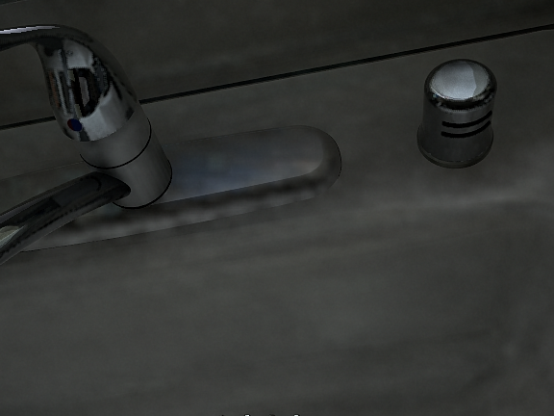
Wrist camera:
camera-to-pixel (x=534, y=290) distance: 448 mm
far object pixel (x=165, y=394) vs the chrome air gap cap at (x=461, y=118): pixel (x=165, y=394)
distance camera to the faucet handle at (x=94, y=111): 338 mm
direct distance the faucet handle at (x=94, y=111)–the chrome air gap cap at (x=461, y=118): 201 mm
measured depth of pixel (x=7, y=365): 485 mm
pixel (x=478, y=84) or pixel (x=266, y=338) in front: pixel (x=478, y=84)
